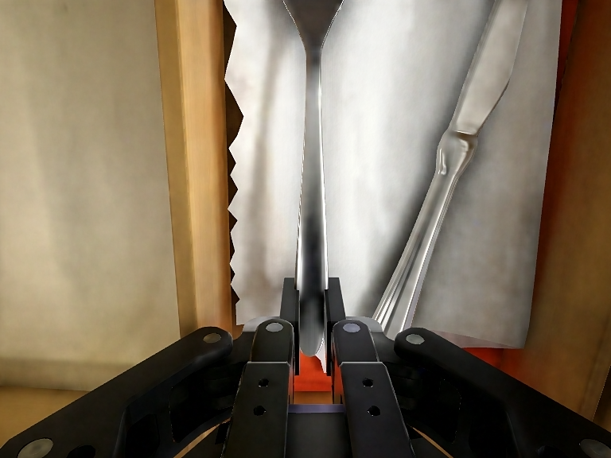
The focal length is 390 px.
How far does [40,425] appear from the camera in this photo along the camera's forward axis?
0.275ft

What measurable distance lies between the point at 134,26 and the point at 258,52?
5.7 centimetres

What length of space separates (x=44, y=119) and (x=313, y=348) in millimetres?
156

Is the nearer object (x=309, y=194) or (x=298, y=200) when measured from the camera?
(x=309, y=194)

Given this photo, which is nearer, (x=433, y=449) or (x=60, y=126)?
(x=433, y=449)

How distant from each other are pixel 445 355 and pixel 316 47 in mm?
108

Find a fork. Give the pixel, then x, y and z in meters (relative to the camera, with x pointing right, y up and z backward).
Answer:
[314,242], at (0.003, -0.005, -0.146)

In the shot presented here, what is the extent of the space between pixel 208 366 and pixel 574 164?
150 millimetres

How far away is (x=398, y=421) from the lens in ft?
0.263

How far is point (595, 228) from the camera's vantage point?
135mm

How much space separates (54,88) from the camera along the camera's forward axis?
16.8 cm

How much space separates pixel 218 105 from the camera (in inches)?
5.91

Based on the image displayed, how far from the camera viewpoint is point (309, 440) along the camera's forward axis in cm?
8.3

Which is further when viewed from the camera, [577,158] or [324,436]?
[577,158]

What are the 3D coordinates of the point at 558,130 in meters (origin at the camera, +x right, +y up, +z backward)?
(0.103, 0.040, -0.158)

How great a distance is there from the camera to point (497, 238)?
0.550ft

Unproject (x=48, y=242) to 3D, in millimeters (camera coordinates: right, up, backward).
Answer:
(-127, -6, -191)

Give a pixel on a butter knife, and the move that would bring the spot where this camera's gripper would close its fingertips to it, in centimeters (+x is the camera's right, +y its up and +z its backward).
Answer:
(499,24), offset (6.9, 10.6, 2.5)

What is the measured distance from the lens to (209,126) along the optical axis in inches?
5.46
